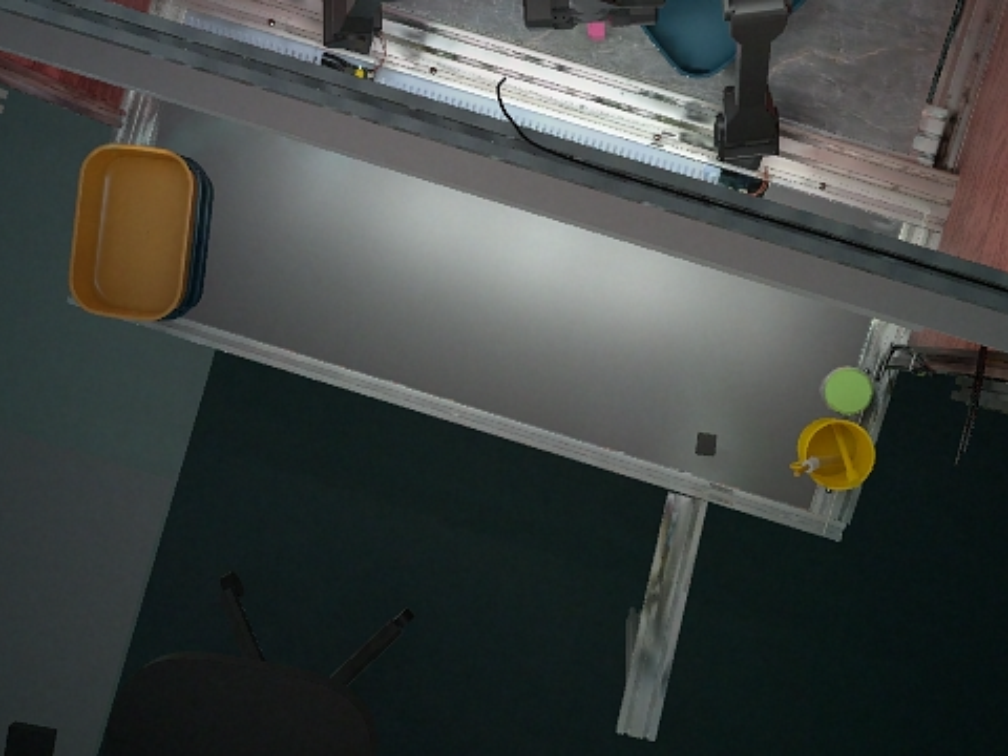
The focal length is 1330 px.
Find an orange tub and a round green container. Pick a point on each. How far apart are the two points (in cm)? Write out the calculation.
Orange tub: at (108, 269), depth ~ 195.7 cm
Round green container: at (836, 389), depth ~ 194.1 cm
Offset across the image ~ 108.1 cm
Depth offset = 195.7 - 194.1 = 1.6 cm
Total distance = sqrt(offset across the image**2 + depth offset**2) = sqrt(108.1**2 + 1.6**2) = 108.1 cm
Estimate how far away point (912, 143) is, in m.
1.98
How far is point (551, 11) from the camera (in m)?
1.84
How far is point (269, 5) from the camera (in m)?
2.02
